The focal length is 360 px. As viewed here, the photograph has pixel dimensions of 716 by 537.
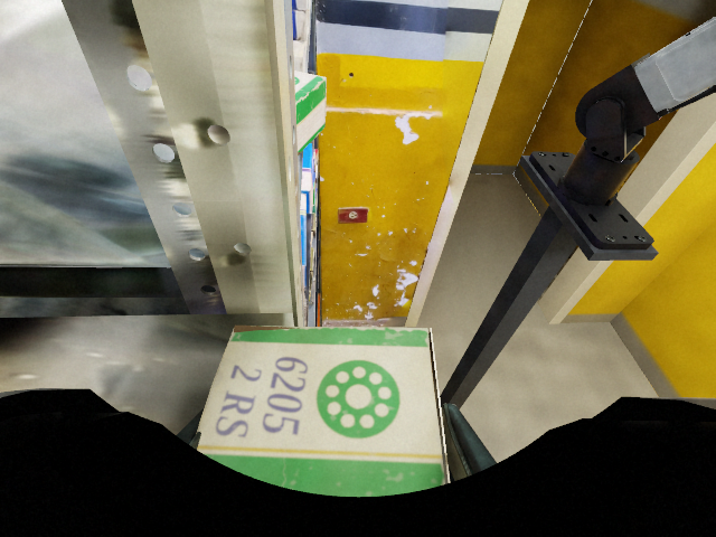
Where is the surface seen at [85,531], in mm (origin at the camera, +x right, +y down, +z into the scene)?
(-10, 10, 13)

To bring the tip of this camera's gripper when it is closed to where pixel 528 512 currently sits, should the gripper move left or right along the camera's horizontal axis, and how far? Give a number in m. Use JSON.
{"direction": "right", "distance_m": 0.016}

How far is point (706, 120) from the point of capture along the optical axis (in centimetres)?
126.0

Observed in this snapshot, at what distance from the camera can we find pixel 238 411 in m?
0.102

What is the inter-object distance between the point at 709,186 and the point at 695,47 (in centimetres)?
159.6

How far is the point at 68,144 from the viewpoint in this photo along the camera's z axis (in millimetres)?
249

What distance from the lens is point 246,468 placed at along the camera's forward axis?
0.092 m

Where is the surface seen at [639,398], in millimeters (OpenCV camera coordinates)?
(11, 5, 14)

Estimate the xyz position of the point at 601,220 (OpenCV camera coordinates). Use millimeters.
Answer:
(289, -57, 425)

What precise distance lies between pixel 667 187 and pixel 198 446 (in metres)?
1.884

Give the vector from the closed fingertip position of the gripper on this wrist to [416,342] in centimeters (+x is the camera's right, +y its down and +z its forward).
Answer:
(2.8, -2.4, 0.4)

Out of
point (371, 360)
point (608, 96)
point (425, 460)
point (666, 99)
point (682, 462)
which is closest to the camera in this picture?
point (682, 462)

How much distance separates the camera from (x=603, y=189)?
0.429 metres

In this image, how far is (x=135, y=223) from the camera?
0.201 m

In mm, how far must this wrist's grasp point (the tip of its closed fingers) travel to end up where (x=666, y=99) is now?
439

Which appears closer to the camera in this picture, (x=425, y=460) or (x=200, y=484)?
(x=200, y=484)

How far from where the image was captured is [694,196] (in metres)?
1.481

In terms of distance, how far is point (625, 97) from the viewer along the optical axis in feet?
1.202

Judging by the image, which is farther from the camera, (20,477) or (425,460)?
(425,460)

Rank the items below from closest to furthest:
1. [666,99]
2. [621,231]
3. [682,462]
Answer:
[682,462] < [666,99] < [621,231]

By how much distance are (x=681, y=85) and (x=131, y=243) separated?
0.475m

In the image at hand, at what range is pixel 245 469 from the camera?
92 mm

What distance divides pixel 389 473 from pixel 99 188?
23.4 centimetres

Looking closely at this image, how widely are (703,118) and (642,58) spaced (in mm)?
1333

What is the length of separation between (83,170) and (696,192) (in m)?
2.011

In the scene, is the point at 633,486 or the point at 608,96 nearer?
the point at 633,486

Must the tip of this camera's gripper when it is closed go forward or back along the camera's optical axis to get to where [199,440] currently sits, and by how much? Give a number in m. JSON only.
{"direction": "back", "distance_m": 0.017}
